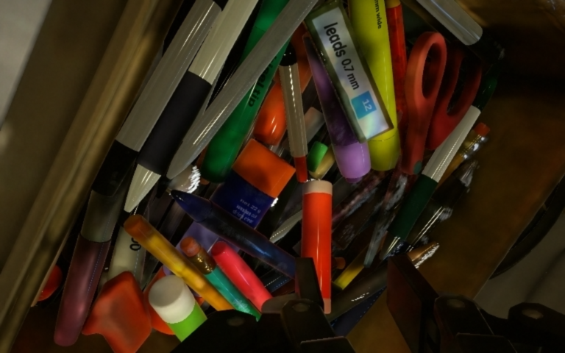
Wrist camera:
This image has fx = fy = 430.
Question: Between the translucent grey pen at (x=297, y=10) and the red tube at (x=312, y=246), what's closest to the camera?
1: the red tube
2: the translucent grey pen
Answer: 2

Question: depth from camera for the green white pen at (x=414, y=209)
1: 23 cm
2: 5 cm
3: 2 cm
4: 11 cm
Answer: 1

Question: The red eraser at (x=130, y=319) from the translucent grey pen at (x=297, y=10), distance?
1: 10 cm
2: 15 cm
Answer: 2

Question: What's the camera depth reading for the scissors at (x=429, y=132)?
1: 22 cm
2: 134 cm
3: 40 cm
4: 73 cm
Answer: 1

Question: distance from camera to the red eraser at (x=130, y=319)?
1: 6 cm
2: 11 cm
3: 33 cm
4: 19 cm
Answer: 4

Question: Estimate the camera's range to the point at (x=87, y=103).
1: 9 cm
2: 34 cm
3: 18 cm
4: 67 cm
Answer: 3

Question: What is the true 3D distance from the green white pen at (x=414, y=209) to the red tube at (x=312, y=246)?
1: 6 cm
2: 11 cm
Answer: 1

